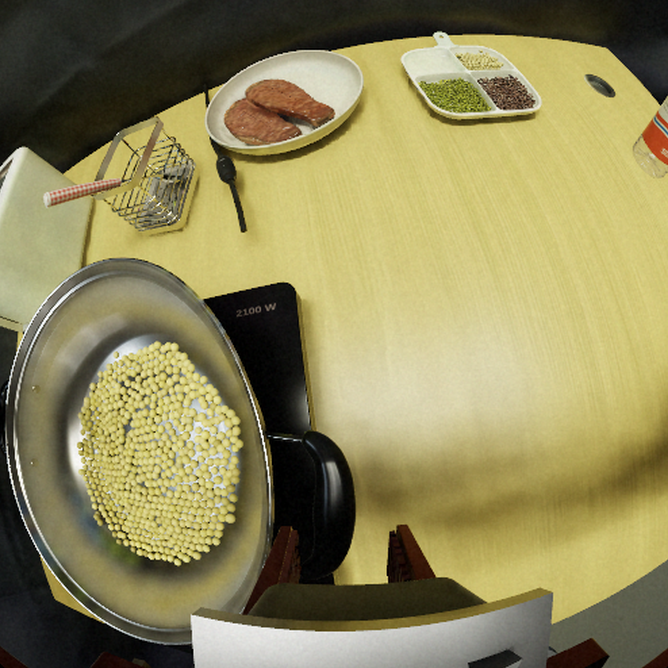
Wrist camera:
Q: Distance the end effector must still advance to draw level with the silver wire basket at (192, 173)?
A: about 22.9 centimetres
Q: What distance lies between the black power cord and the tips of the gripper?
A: about 35.3 centimetres
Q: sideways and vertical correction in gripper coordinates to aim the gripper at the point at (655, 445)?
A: right: 31.9 centimetres, down: 3.4 centimetres
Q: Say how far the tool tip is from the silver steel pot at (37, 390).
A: about 30.3 centimetres
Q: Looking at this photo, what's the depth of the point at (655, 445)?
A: about 20.3 centimetres
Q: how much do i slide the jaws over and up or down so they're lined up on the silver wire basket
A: left: 17.7 centimetres, up: 28.1 centimetres
